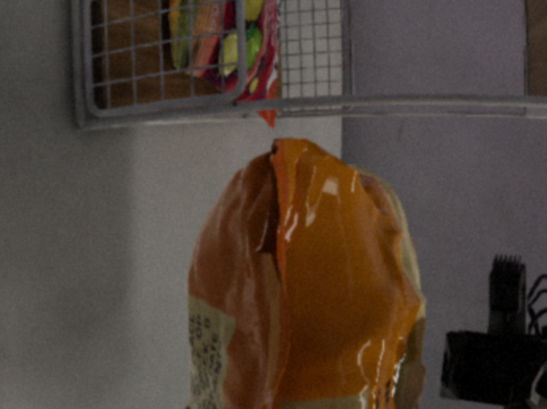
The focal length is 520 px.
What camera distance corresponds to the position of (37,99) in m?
0.193

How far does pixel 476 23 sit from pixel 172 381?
86.4 cm

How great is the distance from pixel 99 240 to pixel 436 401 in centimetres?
85.2

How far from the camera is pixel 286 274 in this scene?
0.083m

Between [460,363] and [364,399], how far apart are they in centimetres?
41.6

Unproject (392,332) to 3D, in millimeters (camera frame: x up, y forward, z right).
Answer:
(-24, 93, 22)

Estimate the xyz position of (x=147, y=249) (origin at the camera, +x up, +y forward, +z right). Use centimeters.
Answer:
(-2.4, 27.9, -7.0)

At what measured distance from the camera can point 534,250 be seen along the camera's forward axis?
852 mm

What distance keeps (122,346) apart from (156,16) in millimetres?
174

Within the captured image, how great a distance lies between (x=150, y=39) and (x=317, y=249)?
0.205m

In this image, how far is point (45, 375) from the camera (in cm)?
19.3

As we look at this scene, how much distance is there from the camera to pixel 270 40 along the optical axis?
346 millimetres

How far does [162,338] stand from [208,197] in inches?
4.27

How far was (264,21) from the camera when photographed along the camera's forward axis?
332 millimetres

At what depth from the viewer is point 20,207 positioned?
0.184m

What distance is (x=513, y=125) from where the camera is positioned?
0.867 m

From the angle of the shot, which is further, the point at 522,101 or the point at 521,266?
the point at 521,266

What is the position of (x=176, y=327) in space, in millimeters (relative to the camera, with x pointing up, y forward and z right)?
(-76, 312, -61)

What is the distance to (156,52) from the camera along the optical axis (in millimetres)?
261
